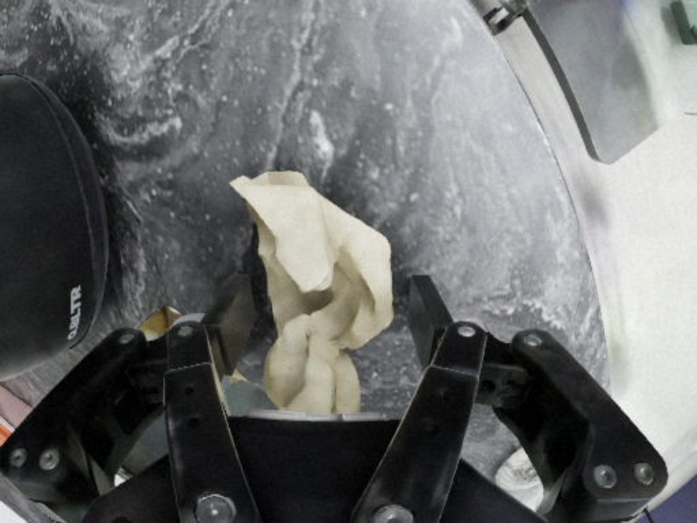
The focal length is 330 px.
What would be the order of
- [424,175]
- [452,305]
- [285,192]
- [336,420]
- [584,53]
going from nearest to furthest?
[336,420] < [285,192] < [424,175] < [452,305] < [584,53]

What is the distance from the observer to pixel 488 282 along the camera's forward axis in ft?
0.443

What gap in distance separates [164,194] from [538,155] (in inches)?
6.07

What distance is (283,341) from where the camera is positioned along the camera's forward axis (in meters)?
0.115

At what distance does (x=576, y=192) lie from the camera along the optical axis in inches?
37.91

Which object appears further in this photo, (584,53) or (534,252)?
(584,53)

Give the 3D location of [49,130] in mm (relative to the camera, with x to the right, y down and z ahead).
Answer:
(-112, -49, 79)

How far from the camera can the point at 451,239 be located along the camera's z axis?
0.416 ft

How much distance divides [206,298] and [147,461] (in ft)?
0.919

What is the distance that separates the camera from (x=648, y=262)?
42.24 inches

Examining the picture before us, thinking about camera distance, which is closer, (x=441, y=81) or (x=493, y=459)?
(x=441, y=81)

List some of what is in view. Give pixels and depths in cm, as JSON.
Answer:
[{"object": "crumpled cream paper", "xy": [336, 290], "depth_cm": 11.4}]

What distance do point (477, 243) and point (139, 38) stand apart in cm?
16.5

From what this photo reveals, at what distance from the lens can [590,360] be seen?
15.8 cm

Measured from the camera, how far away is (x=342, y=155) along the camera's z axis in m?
0.114

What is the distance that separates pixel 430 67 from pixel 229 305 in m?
0.109

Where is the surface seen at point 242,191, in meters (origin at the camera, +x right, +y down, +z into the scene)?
(-0.029, -0.019, 0.084)

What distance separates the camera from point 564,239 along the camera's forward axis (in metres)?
0.127
